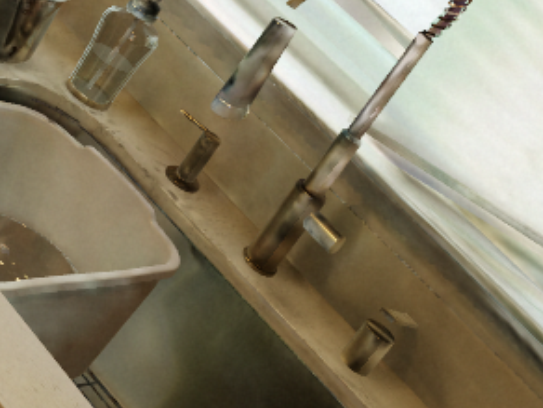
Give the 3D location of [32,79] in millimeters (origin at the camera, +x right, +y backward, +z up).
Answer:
(-298, -1752, 156)

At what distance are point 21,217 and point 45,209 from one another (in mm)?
39

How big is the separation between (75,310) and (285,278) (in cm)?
29.1

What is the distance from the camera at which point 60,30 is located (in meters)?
1.94

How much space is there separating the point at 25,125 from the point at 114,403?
1.193 feet

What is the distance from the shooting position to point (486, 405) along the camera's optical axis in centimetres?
161.2

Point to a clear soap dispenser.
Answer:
(110, 69)

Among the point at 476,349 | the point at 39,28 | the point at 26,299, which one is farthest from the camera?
the point at 39,28

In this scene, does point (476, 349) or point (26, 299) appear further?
point (476, 349)

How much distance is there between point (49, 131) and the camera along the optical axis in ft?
5.79

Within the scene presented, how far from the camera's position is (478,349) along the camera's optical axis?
161.8cm

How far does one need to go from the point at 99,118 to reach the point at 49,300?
14.20 inches

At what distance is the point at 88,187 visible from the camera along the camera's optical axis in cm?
173.6

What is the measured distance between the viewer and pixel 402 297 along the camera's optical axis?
167.2 cm

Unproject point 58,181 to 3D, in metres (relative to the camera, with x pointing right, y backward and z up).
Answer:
(-0.266, -1.758, 0.028)

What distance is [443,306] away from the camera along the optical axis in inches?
64.68

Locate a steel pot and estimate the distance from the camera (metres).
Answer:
(2, 19), 1.688 metres

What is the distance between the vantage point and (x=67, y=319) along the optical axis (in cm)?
154.2
